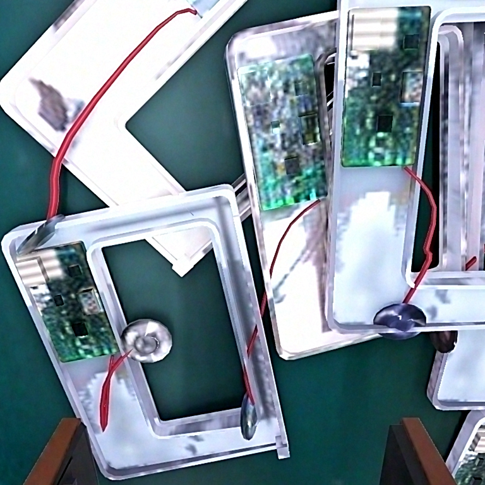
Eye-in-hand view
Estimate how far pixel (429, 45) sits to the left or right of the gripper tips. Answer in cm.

4.4 right

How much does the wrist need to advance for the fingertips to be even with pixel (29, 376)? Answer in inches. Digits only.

1.3

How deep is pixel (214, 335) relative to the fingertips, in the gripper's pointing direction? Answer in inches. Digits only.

1.6

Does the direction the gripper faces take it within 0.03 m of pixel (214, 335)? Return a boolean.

True

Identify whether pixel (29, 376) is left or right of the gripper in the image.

left

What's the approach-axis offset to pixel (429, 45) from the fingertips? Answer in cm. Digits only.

3.3

